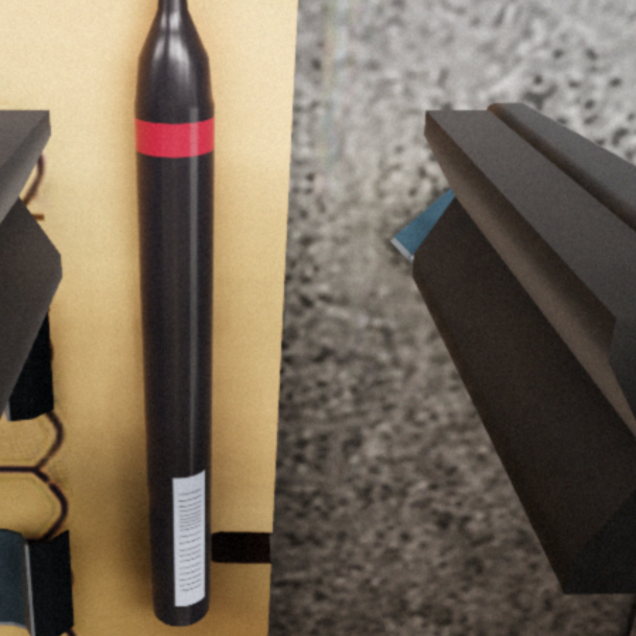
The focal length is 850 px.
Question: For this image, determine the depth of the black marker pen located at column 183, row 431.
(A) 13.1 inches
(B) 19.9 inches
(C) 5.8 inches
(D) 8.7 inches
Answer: C

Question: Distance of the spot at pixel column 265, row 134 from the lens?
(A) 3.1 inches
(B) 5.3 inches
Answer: B

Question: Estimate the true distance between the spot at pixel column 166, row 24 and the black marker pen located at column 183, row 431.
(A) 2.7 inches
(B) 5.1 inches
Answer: A

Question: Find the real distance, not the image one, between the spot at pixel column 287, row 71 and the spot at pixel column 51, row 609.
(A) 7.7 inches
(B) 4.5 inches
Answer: B

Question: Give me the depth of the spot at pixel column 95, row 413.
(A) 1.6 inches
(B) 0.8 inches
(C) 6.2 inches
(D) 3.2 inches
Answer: C

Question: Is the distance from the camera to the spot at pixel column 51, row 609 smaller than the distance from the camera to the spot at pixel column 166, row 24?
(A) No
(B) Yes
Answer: A

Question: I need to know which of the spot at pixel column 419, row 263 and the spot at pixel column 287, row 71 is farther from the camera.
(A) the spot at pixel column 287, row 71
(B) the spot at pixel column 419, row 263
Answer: A

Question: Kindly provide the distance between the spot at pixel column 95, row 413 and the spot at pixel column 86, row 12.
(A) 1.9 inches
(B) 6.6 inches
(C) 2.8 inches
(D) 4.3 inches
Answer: C

